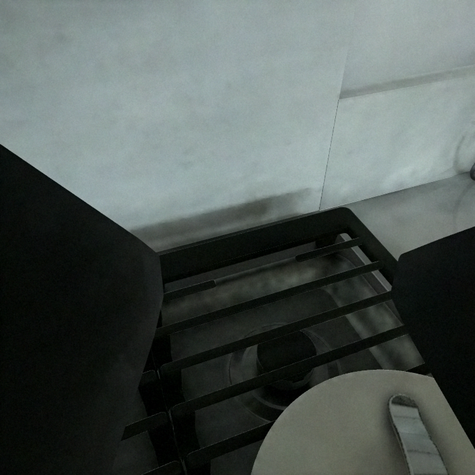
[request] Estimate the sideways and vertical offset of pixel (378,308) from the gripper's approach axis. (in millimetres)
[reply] The alignment correction needed for pixel (378,308) in gripper coordinates is 132 mm to the right and 220 mm down.
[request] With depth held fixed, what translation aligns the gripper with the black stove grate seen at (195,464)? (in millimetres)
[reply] Aiming the tool tip at the black stove grate seen at (195,464) without moving forward requires 37 mm to the left and 212 mm down.
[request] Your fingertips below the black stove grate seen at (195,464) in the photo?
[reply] No.
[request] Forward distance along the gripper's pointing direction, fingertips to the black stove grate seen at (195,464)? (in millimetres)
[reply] To be level with the black stove grate seen at (195,464), the gripper must still advance 81 mm.
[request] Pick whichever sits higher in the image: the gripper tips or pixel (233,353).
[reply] The gripper tips are higher in the image.
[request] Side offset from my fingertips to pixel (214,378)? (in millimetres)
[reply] The arm's lateral step to align the jaws with pixel (214,378) is 31 mm to the left.
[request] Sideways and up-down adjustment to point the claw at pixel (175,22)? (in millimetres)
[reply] To point right at pixel (175,22), I need to shift 58 mm to the left and 31 mm up.
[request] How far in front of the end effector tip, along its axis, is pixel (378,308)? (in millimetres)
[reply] The forward offset of pixel (378,308) from the gripper's fingertips along the tool axis is 244 mm.
